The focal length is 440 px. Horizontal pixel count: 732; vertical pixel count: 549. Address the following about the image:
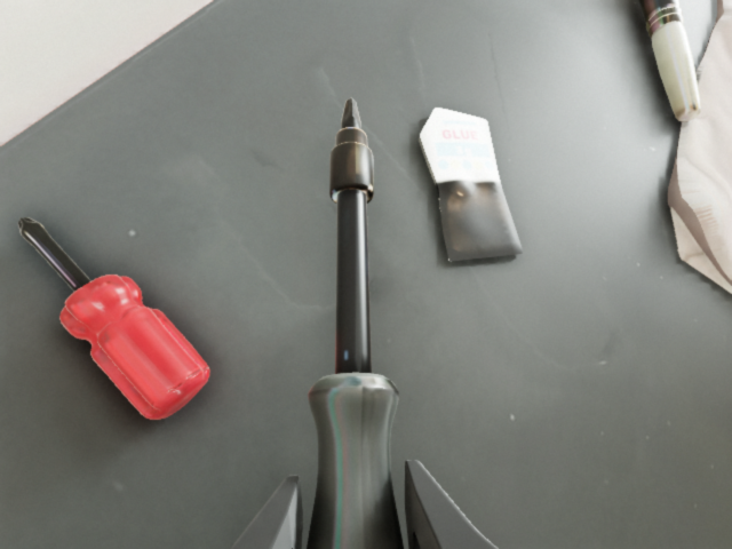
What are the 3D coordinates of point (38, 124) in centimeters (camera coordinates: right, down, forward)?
(-13.0, -5.9, 17.5)

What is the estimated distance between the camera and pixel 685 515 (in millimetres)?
179

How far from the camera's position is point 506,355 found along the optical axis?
185 millimetres

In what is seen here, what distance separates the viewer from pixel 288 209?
18.6 cm

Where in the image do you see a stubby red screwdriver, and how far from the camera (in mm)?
[156,353], 137 mm

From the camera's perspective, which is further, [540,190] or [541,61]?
[541,61]

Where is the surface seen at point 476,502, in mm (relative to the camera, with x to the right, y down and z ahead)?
(41, 84, 163)

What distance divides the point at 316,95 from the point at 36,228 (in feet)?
0.41

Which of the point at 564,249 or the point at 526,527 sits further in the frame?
the point at 564,249

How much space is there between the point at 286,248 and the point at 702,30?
316 millimetres

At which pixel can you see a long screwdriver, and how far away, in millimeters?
[357,485], 96 millimeters

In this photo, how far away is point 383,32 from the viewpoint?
0.754 feet

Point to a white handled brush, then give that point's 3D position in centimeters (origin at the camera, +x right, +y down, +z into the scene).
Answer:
[681, 79], at (17.7, -11.0, 24.9)

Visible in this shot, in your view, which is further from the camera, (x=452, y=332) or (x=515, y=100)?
(x=515, y=100)

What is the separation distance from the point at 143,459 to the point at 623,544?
0.18m

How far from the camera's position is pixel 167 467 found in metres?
0.15

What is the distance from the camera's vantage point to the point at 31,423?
14.2 centimetres

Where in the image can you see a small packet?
(447,156)

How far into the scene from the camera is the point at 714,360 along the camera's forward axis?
0.680 feet

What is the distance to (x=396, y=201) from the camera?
0.20 m

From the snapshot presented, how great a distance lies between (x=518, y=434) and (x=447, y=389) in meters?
0.03
